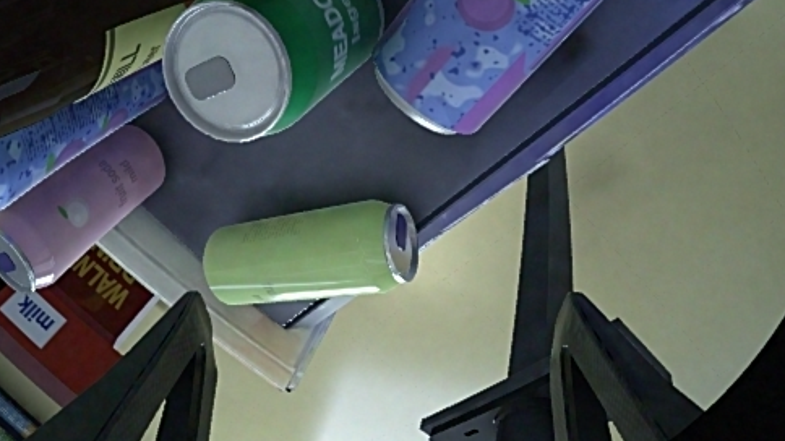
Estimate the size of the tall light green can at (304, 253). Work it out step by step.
Physical size ~ 14.7 cm
Edges: (202, 263), (418, 242)
Size in the image = sqrt((418 - 202)**2 + (263 - 242)**2) = 217 px
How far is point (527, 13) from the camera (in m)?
0.18
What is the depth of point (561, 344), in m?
0.11
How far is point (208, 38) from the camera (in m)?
0.17
